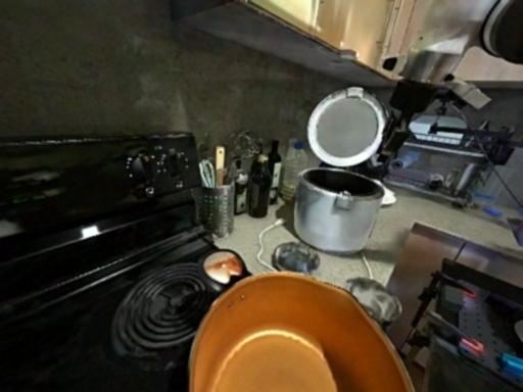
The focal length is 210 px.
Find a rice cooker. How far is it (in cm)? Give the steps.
Pixel: (345, 221)
Edge pixels: (295, 199), (374, 222)
Size in pixels = sqrt((374 - 295)**2 + (222 - 199)**2) = 82 px
Real size ~ 24.8 cm
Depth = focal length * real size / size in pixels = 210 * 24.8 / 82 = 63.5 cm
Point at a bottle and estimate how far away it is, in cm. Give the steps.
Pixel: (257, 191)
Edge pixels: (257, 218), (262, 164)
Size in pixels = sqrt((262 - 257)**2 + (218 - 164)**2) = 54 px
Real size ~ 21.2 cm
Depth = focal length * real size / size in pixels = 210 * 21.2 / 54 = 82.4 cm
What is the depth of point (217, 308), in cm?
26.6
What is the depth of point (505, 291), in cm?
65.2
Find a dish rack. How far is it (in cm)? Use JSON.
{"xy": [447, 196], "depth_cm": 114.9}
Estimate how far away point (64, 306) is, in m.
0.402
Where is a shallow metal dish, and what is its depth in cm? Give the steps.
Pixel: (290, 253)
Edge pixels: (273, 254), (319, 261)
Size in pixels = sqrt((319 - 273)**2 + (261 - 254)**2) = 47 px
Real size ~ 13.2 cm
Depth = focal length * real size / size in pixels = 210 * 13.2 / 47 = 59.0 cm
